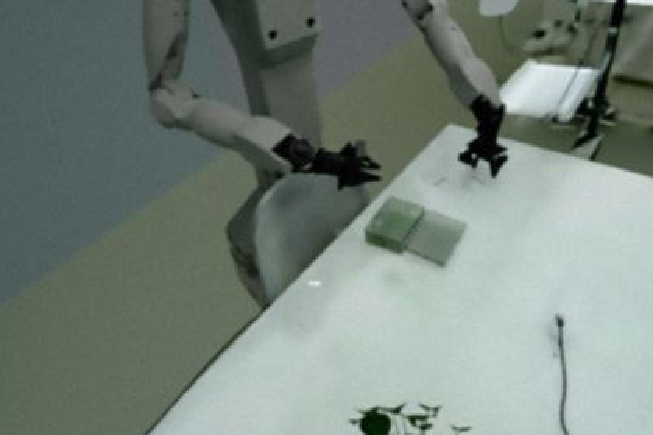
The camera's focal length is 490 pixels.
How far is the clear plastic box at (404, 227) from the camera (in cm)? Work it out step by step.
Real size ≈ 23.9 cm
Opposite edges: (372, 216), (454, 246)
Size in the image = √((454 − 372)² + (246 − 216)²) = 87 px
Distance = focal length × real size / size in the image = 490 × 23.9 / 87 = 134.6 cm
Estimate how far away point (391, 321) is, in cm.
113.6
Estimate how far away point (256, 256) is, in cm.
119.5
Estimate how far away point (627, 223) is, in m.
1.310
